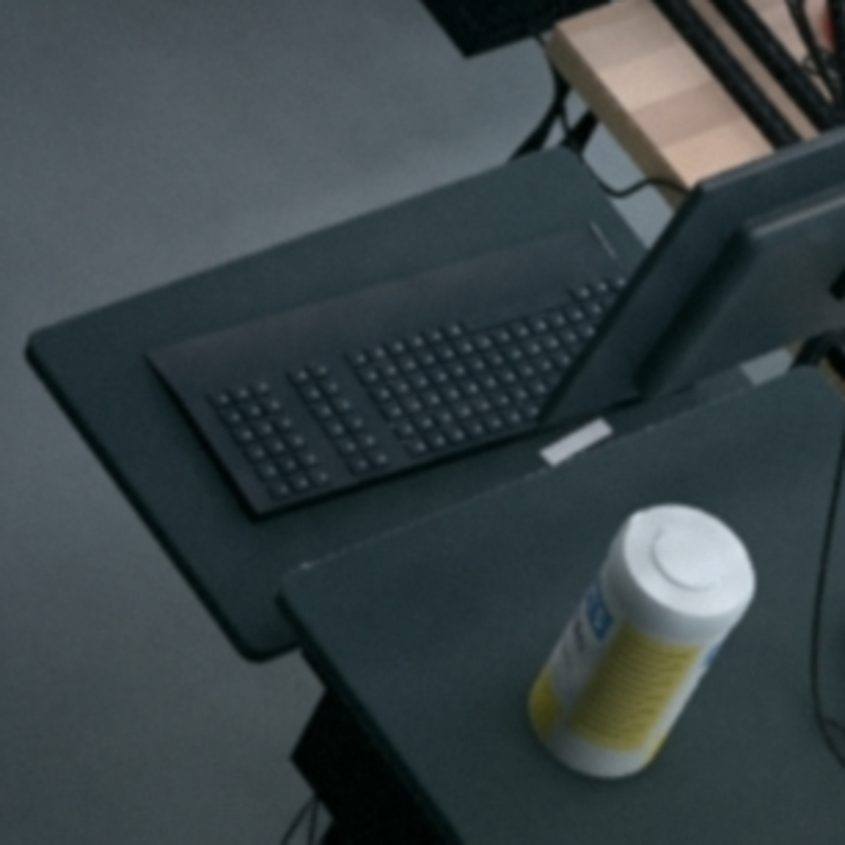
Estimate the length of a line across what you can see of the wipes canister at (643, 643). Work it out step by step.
True span ≈ 10.4 cm
Edges: (580, 604), (698, 678)
Apparent span = √((698 - 580)² + (678 - 604)²) = 139 px
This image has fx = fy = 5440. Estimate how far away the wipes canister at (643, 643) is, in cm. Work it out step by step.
Distance from the camera = focal length × true span / apparent span = 5440 × 10.4 / 139 = 407.0 cm
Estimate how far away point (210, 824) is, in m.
5.158
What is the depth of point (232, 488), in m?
4.283
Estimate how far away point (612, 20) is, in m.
4.871
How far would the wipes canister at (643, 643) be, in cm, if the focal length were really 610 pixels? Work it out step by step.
Distance from the camera = focal length × true span / apparent span = 610 × 10.4 / 139 = 45.6 cm
